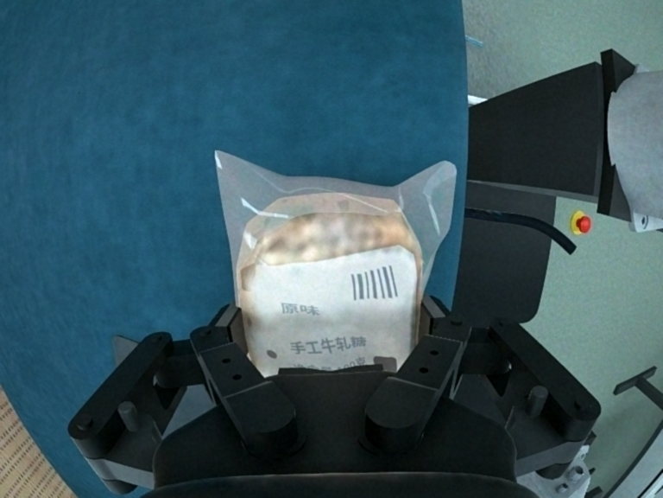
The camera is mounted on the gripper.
Q: Figure out whether point <347, 247> or point <274, 4> is nearer the camera. Reply in plain English.
A: Comparing point <274, 4> and point <347, 247>, the smaller distance from the camera belongs to point <347, 247>.
Q: the depth at point <523, 395>? Reply in plain English.
A: In camera coordinates, point <523, 395> has a depth of 2.7 inches.
Q: Taking 7 inches as the threshold, is point <82, 398> beyond it from the camera?
A: Yes
Q: I want to know how far point <523, 395> is from point <347, 247>. Reply in plain English.
A: In the real scene, point <523, 395> and point <347, 247> are separated by 3.2 inches, point to point.
Q: What's the z-distance of point <5, 186> from the camera? Reply in plain English.
A: The range from the camera to point <5, 186> is 7.5 inches.
